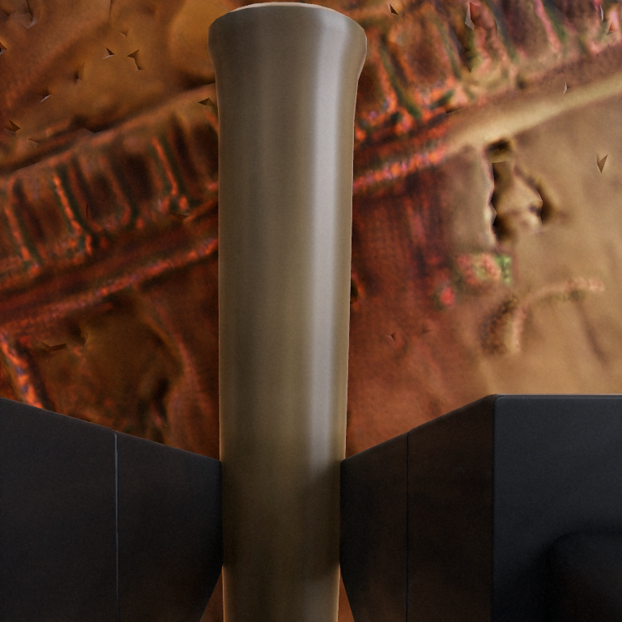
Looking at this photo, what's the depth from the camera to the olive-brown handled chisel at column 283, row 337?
9.0 cm from the camera.
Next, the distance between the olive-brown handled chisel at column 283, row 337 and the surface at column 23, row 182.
I'd say 6.3 cm.
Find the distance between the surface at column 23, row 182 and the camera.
Roughly 11.5 cm from the viewpoint.
